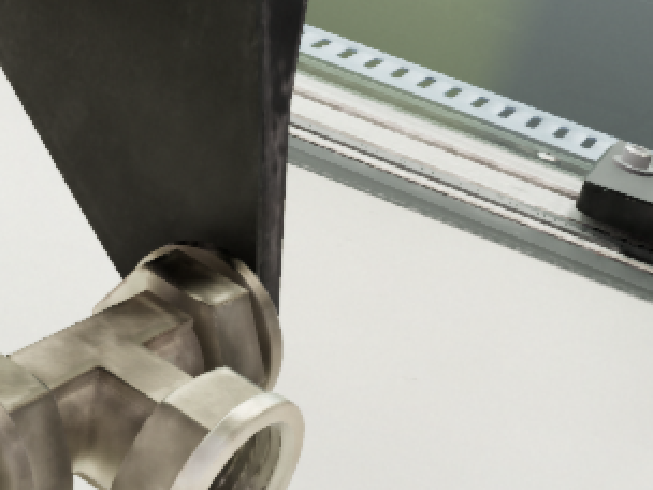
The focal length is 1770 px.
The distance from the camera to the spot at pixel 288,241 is 47.9 cm.
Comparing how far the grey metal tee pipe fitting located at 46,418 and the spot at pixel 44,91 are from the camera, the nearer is the grey metal tee pipe fitting located at 46,418.
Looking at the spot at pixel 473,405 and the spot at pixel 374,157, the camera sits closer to the spot at pixel 473,405.
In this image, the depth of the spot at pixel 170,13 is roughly 24.2 cm.
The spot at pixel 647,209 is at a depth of 53.9 cm.
